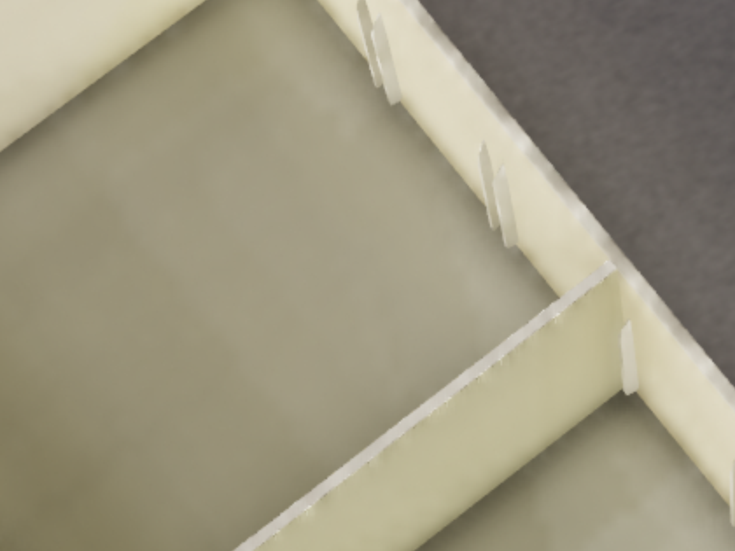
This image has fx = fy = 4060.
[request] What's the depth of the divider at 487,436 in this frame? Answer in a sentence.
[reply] It's about 26.6 inches away.
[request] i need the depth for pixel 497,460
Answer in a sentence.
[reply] I'd say 27.3 inches.
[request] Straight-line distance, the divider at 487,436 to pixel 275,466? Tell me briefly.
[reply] Around 2.0 inches.
